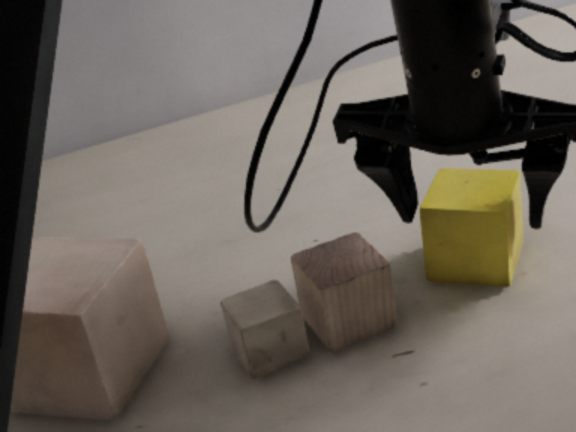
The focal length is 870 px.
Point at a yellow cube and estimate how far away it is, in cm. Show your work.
Pixel: (476, 212)
Opposite edges: (471, 169), (471, 284)
Size in pixels = 284 - 169 = 115 px
Physical size ≈ 8.2 cm
Depth = focal length * physical size / size in pixels = 870 * 8.2 / 115 = 62.0 cm
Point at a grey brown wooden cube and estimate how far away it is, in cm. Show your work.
Pixel: (365, 305)
Opposite edges: (329, 241), (363, 338)
Size in pixels = sqrt((363 - 329)^2 + (338 - 241)^2) = 103 px
Physical size ≈ 6.8 cm
Depth = focal length * physical size / size in pixels = 870 * 6.8 / 103 = 57.4 cm
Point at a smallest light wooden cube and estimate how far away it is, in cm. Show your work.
Pixel: (264, 317)
Opposite edges: (251, 288), (280, 367)
Size in pixels = sqrt((280 - 251)^2 + (367 - 288)^2) = 84 px
Physical size ≈ 5.4 cm
Depth = focal length * physical size / size in pixels = 870 * 5.4 / 84 = 55.9 cm
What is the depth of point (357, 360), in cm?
55.1
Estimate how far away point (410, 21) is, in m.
0.486
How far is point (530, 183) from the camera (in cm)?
55.4
